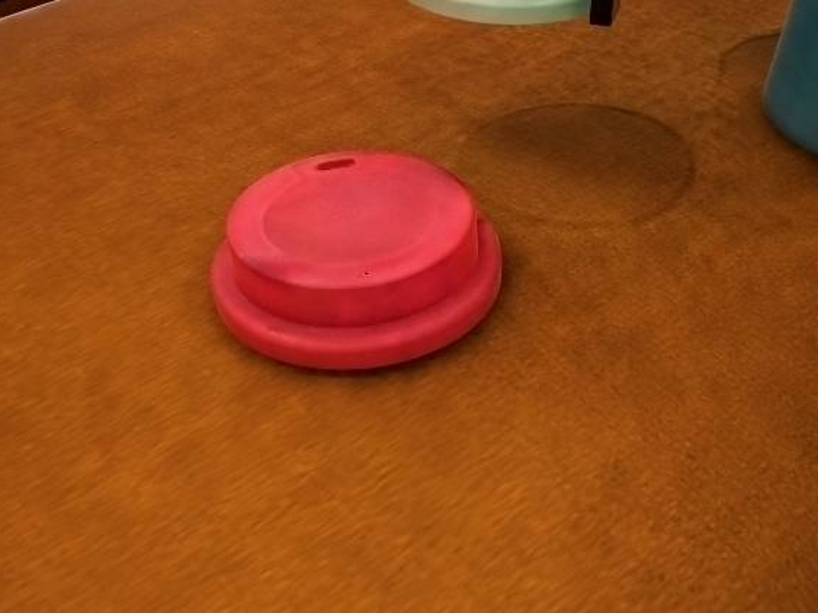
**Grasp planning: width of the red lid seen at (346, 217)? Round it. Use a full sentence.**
The real-world width of the red lid seen at (346, 217) is close to 0.10 metres.

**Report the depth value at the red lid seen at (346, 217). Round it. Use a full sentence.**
The distance from the camera to the red lid seen at (346, 217) is 0.38 metres.

